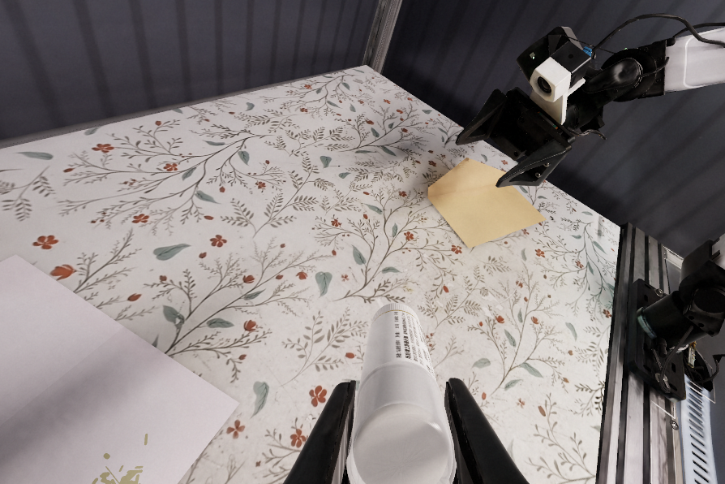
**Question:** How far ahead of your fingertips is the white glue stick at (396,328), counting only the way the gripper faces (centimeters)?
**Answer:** 4 cm.

